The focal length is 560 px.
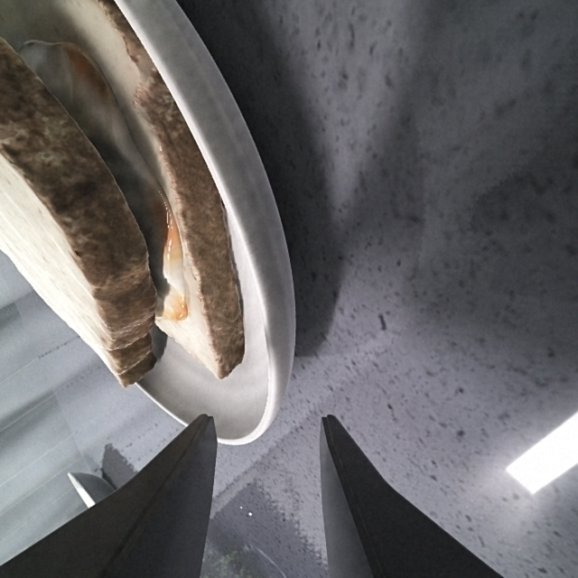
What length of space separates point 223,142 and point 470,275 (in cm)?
5.6

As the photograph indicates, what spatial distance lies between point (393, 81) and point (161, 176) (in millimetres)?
70

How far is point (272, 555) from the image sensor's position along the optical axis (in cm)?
35.9

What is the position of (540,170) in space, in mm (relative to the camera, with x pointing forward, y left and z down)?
(92, -41, -19)

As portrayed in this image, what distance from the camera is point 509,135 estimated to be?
0.093 meters

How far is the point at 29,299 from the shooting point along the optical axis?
1.754 feet

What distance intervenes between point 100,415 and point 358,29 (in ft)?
1.820

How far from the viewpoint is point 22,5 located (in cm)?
15.6

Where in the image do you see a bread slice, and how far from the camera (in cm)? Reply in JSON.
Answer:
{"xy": [51, 170], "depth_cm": 12.8}

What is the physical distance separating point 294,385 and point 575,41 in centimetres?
14.8

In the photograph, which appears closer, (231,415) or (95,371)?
(231,415)

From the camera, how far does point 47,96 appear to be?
0.131 metres

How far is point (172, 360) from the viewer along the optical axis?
0.805ft

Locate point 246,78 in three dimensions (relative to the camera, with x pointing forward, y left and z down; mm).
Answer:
(135, 10, -50)

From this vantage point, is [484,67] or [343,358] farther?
[343,358]

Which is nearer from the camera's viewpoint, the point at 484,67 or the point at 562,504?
the point at 484,67

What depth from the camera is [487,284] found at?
0.371ft

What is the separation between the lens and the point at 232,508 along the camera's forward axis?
370mm
